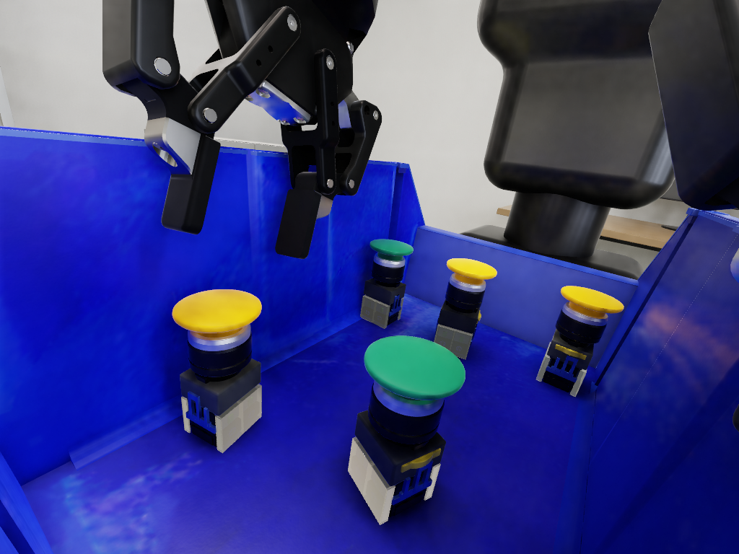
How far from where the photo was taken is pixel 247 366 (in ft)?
0.575

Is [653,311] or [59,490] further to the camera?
[653,311]

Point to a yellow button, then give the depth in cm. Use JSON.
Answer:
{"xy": [215, 363], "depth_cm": 15.3}

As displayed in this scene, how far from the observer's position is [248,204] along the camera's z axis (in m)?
0.197

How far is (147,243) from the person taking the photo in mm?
158

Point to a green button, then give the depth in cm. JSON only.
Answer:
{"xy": [400, 479], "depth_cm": 13.8}

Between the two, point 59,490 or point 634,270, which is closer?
point 59,490

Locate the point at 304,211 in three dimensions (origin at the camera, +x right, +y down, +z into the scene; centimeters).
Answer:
(-3.5, -3.6, 17.9)

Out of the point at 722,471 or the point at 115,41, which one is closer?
the point at 722,471

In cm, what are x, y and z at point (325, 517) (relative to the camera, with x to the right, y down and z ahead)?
(-2.0, 10.8, 14.5)

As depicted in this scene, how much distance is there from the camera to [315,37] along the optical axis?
0.514 ft

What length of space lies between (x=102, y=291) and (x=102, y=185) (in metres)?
0.047

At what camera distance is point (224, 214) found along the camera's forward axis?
18.6cm

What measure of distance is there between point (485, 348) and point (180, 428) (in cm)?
24.1

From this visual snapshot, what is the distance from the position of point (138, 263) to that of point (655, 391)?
23.8 cm

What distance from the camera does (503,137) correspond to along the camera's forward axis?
0.427 metres

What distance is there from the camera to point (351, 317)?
31.4 cm

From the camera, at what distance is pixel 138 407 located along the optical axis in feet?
0.571

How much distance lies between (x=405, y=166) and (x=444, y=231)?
9.3 centimetres
